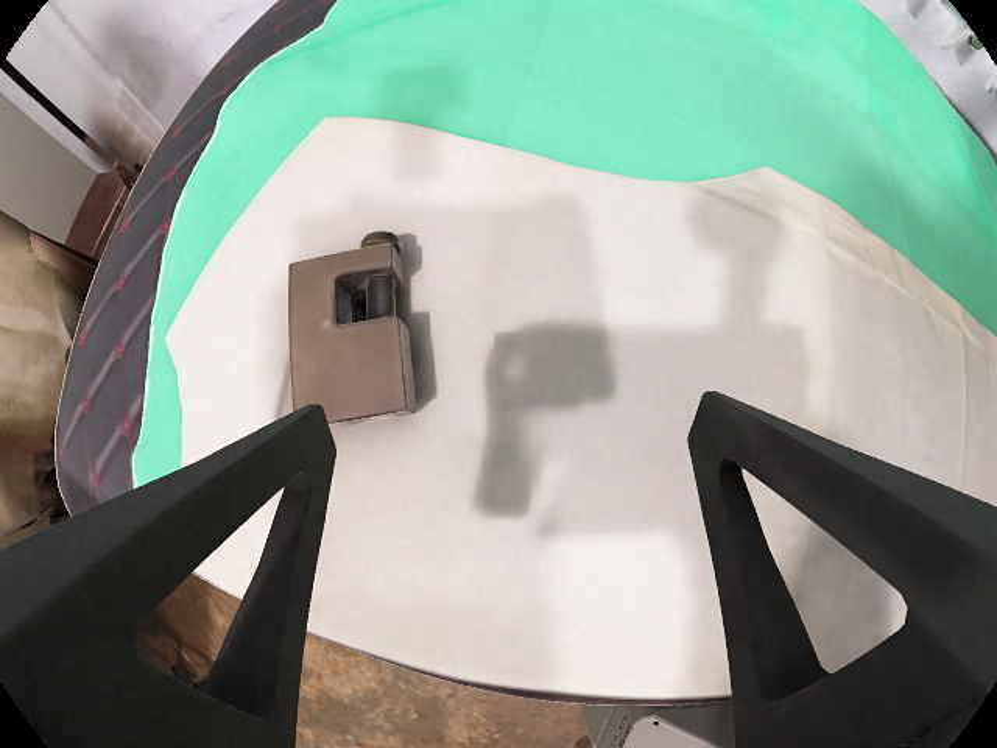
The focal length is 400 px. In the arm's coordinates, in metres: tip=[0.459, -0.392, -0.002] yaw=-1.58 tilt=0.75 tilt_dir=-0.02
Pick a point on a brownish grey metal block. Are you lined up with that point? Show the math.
Brownish grey metal block: at (360, 351)
Where the gripper would land if lowered straight down: (505, 433)
Gap right in the image ≈ -0.053 m
Gap up in the image ≈ 0.029 m
Image right, in the arm's axes = (cos(yaw), sin(yaw)) = (cos(-1.58), sin(-1.58)) = (-0.009, -1.000)
Image up, in the arm's axes = (-sin(yaw), cos(yaw)) = (1.000, -0.009)
Move = gap right · image right + gap up · image up = -0.053 · (-0.009, -1.000) + 0.029 · (1.000, -0.009) = (0.029, 0.053) m
New position = tip + move = (0.459, -0.392) + (0.029, 0.053) = (0.488, -0.339) m
Distance to move = √(0.029² + 0.053²) = 0.060 m
Lined up (within 0.02 m)? 0.060 ≥ 0.02, so no
